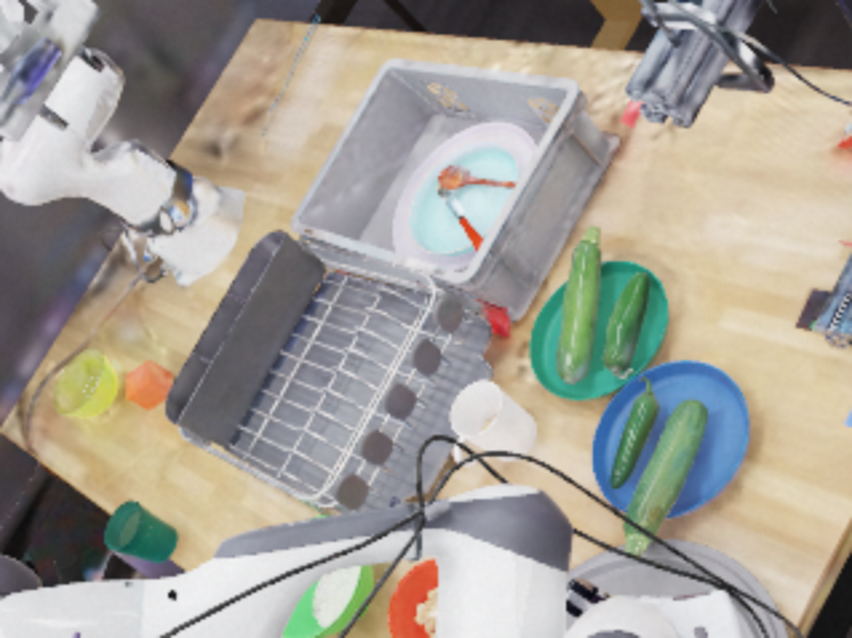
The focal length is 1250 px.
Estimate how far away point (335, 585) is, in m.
1.56
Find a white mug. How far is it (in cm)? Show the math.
Location: (492, 401)
Edges: (451, 412), (533, 420)
Size in pixels = √((533 − 451)² + (420 − 412)²) = 82 px
Real size ≈ 9.7 cm
Depth = focal length × real size ÷ size in pixels = 1250 × 9.7 ÷ 82 = 147.9 cm
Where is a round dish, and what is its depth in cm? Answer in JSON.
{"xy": [490, 156], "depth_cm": 175.3}
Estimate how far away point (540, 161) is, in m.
1.54
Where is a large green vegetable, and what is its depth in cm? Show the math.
Location: (583, 308)
Edges: (570, 384), (591, 227)
Size in pixels = √((591 − 570)² + (384 − 227)²) = 158 px
Real size ≈ 19.7 cm
Depth = focal length × real size ÷ size in pixels = 1250 × 19.7 ÷ 158 = 155.9 cm
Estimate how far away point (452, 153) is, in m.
1.78
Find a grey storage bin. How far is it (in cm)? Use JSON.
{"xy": [401, 110], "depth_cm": 184.8}
